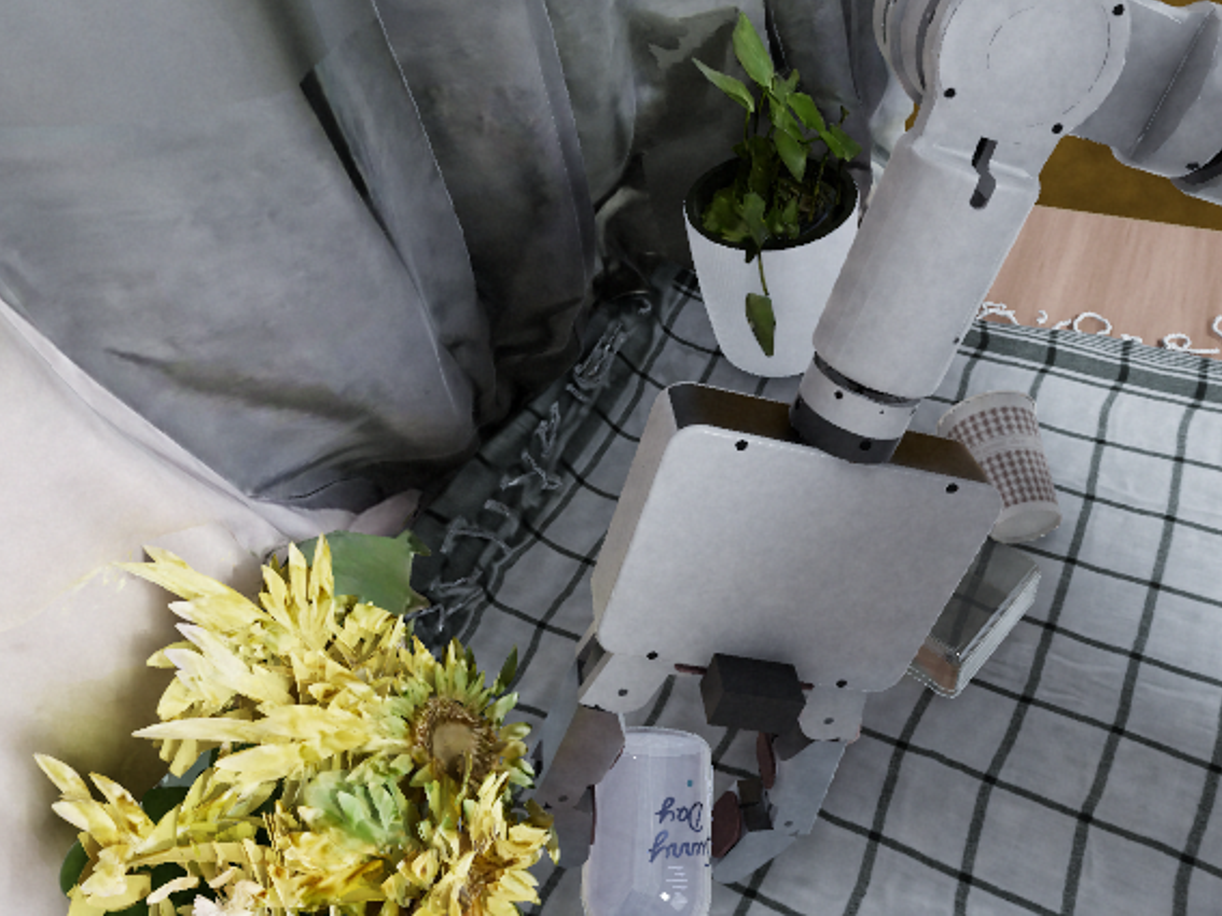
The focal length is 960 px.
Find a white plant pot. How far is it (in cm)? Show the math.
Position in the image: (770, 281)
Endpoints: (761, 374), (779, 75)
Apparent span = sqrt((779 - 761)^2 + (374 - 75)^2) = 300 px
Actual span: about 25.3 cm
Depth = focal length * actual span / apparent span = 960 * 25.3 / 300 = 81.0 cm
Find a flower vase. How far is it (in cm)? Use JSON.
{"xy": [302, 746], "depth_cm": 39.7}
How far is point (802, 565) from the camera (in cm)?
41.9
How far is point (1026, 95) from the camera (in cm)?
33.0
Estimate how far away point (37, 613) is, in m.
0.451
